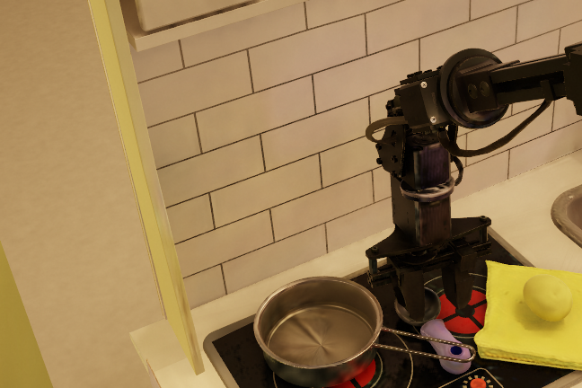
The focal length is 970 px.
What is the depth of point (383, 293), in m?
0.809
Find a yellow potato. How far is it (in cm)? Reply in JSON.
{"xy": [545, 305], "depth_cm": 74.1}
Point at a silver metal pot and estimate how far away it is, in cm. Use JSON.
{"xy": [336, 322], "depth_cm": 78.2}
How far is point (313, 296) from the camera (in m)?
0.793
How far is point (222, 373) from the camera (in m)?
0.748
